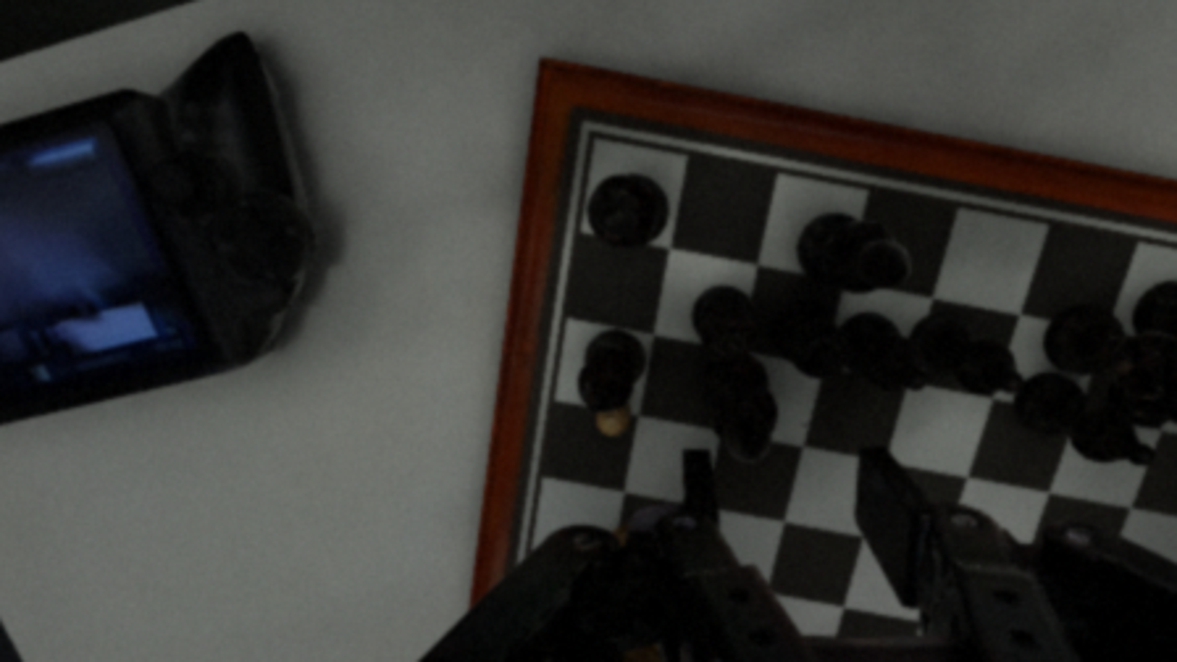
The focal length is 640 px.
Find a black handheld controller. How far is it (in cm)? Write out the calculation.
Position in the image: (103, 287)
Edge pixels: (4, 124), (101, 401)
Span in pixels = sqrt((101 - 4)^2 + (401 - 124)^2) = 293 px
Actual span: about 11.9 cm
Distance = focal length * actual span / span in pixels = 640 * 11.9 / 293 = 26.0 cm
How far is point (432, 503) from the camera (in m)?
0.331
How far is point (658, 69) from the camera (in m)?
0.280
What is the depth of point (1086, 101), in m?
0.276
